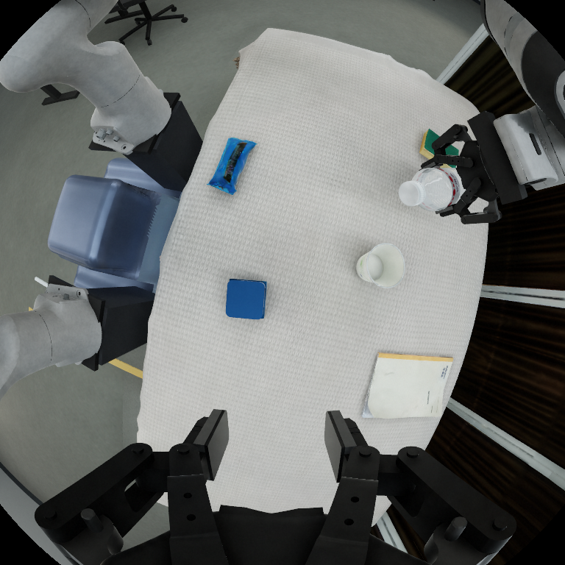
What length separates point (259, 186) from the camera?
0.44m

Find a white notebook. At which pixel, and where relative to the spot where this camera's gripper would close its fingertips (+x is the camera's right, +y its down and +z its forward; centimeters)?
(386, 395), offset (21.7, 15.3, 32.3)

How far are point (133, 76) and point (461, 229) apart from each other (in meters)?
0.74

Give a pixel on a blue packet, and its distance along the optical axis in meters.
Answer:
(229, 165), 0.408 meters

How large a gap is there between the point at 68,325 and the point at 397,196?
702mm

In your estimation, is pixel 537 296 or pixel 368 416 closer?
pixel 368 416

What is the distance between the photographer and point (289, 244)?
44.5cm

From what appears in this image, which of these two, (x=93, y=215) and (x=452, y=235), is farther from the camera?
(x=452, y=235)

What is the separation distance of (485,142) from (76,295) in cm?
72.2

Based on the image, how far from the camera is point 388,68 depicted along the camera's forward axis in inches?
17.53

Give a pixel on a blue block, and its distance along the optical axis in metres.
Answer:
(251,304), 0.384 metres

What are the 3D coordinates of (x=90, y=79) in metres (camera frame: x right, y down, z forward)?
(-0.300, -0.317, 0.206)

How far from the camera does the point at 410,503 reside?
0.193 ft

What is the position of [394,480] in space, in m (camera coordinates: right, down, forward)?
(0.043, 0.075, 0.066)

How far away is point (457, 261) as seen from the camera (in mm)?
455

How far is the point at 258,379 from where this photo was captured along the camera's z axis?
0.45m

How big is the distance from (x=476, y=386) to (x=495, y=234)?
1.807ft

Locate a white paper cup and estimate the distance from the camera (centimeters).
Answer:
[379, 264], 44.2 centimeters

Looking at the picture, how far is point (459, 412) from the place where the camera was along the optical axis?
26.91 inches

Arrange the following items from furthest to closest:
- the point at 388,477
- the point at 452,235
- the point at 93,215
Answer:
the point at 452,235 → the point at 93,215 → the point at 388,477

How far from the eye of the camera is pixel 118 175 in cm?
77.3
